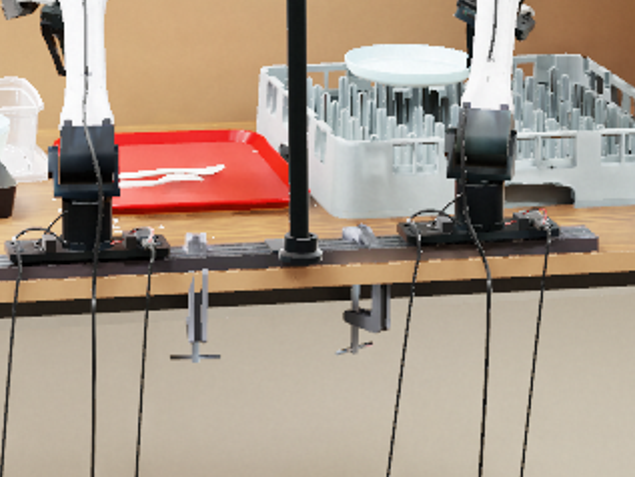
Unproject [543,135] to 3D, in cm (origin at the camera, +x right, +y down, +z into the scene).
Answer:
(29.9, -13.6, 428.7)

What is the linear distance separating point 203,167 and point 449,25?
0.54 meters

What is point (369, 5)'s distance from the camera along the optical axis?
189.04 inches

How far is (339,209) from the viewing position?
13.950 ft

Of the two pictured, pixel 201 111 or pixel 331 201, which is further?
pixel 201 111

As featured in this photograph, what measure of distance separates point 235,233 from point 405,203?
24.2cm

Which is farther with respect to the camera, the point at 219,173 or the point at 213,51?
the point at 213,51

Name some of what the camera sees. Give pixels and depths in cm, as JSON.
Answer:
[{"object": "light blue plate", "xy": [431, 69], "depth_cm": 454.5}, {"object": "grey dishwasher rack", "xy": [579, 105], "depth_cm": 463.1}]

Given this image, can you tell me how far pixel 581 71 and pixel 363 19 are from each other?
0.33 metres

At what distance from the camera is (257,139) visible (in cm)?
462.1

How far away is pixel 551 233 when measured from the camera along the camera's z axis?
13.384 ft

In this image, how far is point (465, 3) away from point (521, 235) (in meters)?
0.48

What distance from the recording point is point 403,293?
4141 mm

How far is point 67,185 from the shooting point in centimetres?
397.1

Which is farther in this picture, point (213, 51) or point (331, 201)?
point (213, 51)

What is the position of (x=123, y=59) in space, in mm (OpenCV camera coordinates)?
(-285, -263, 4737)

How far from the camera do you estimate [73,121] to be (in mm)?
3955

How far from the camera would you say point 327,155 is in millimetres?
4284
